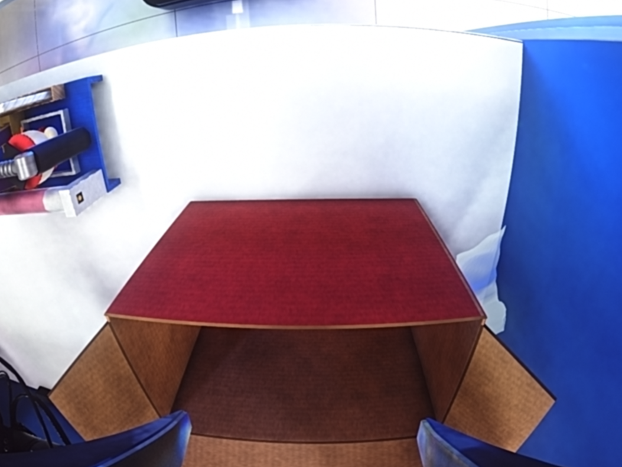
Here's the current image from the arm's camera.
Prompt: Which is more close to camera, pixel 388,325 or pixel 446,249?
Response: Pixel 388,325 is closer.

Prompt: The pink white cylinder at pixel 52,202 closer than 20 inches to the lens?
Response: Yes.

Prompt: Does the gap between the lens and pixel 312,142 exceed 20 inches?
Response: No.

